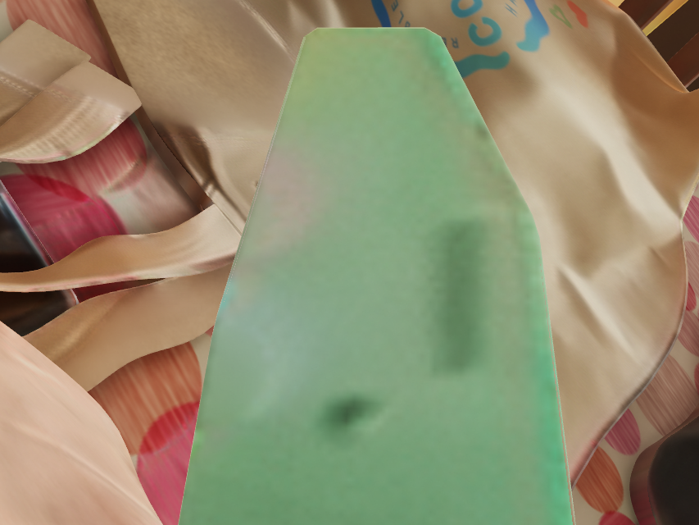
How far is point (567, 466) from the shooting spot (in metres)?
0.095

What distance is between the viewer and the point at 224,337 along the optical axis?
0.325 feet

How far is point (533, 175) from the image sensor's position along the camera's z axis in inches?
16.79

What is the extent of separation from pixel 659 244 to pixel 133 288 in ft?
0.969

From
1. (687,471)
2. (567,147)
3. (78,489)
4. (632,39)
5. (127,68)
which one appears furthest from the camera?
(632,39)

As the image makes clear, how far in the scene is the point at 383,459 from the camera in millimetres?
95

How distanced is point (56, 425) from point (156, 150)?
0.637 ft

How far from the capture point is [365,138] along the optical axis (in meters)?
0.106

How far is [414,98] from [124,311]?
216 millimetres

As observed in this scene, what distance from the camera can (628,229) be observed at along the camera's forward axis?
45.7cm

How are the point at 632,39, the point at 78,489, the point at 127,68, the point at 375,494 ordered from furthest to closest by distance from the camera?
the point at 632,39 → the point at 127,68 → the point at 78,489 → the point at 375,494

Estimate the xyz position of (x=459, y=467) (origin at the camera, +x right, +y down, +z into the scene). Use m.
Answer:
(0.012, 0.023, 0.095)

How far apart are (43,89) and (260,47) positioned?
0.114m

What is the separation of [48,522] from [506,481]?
111 mm

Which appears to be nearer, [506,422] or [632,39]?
[506,422]

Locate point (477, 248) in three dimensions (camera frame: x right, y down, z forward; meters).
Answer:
(0.015, -0.002, 0.102)

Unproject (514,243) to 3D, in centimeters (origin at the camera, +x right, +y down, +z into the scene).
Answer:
(2.0, -0.2, 10.2)

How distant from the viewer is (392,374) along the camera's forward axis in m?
0.098

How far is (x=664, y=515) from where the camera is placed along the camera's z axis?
0.406 metres

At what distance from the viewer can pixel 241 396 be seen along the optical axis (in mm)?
97

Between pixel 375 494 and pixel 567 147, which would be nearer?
pixel 375 494

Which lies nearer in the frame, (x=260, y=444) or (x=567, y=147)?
(x=260, y=444)
